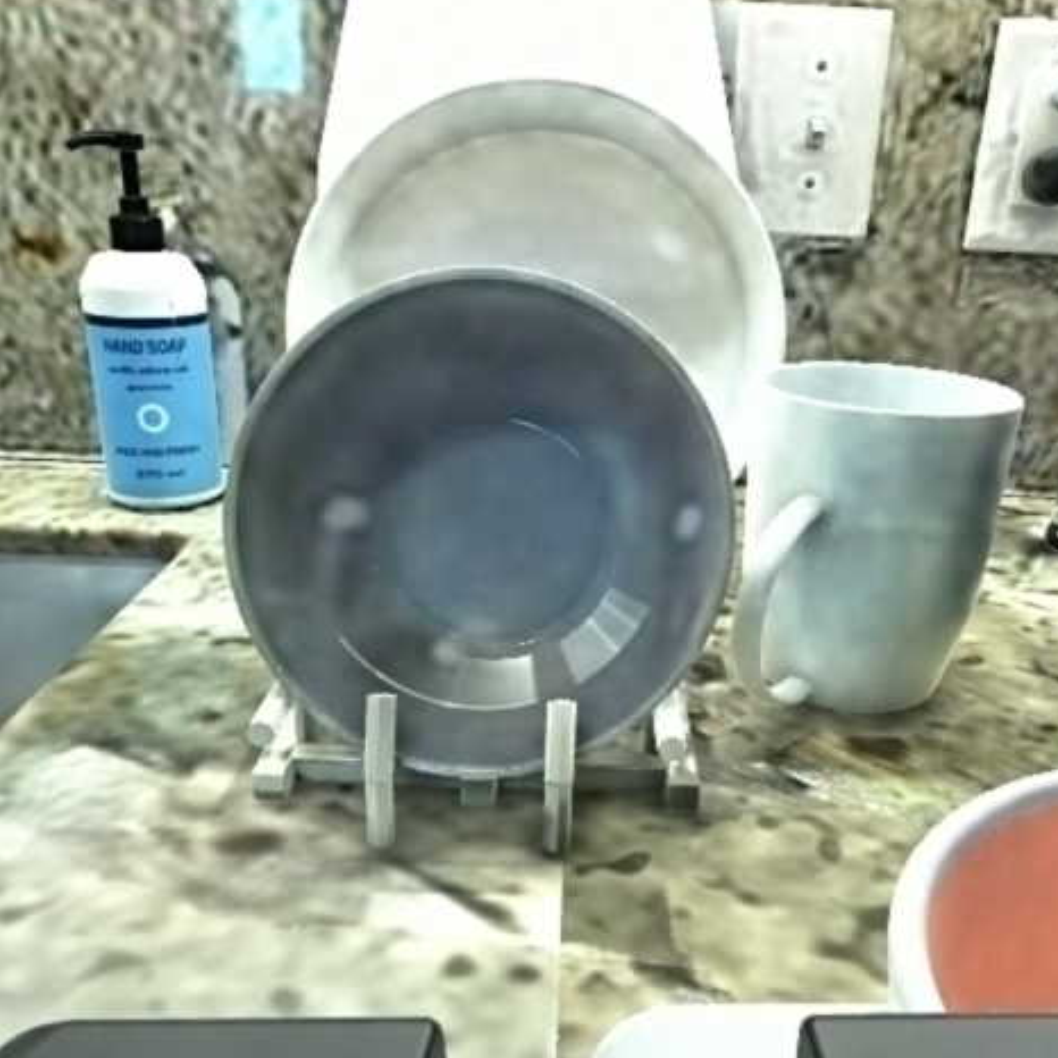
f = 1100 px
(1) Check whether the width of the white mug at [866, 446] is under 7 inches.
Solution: Yes.
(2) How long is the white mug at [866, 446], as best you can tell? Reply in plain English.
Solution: 5.4 inches end to end.
